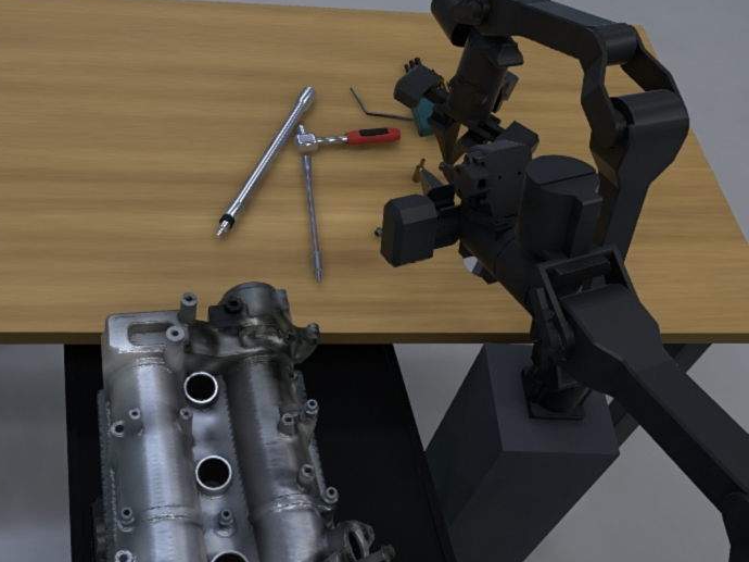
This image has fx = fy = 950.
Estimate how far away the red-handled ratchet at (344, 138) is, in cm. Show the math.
Actual span ≈ 15.0 cm
Opposite edges: (294, 138), (400, 138)
Apparent span = 400 - 294 = 106 px
Distance from the camera = focal length * actual span / apparent span = 950 * 15.0 / 106 = 134.4 cm
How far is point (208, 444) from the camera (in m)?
0.819
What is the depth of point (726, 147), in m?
2.635
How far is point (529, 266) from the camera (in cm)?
77.4
